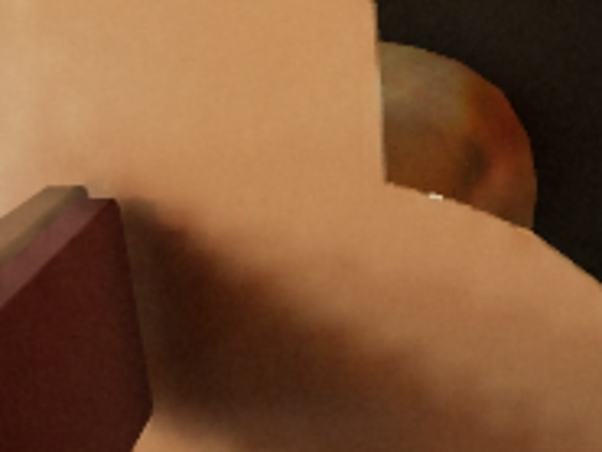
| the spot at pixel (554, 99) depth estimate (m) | 0.095 |
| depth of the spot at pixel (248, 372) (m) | 0.078 |
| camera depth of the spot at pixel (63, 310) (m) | 0.066 |
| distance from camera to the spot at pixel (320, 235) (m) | 0.068 |
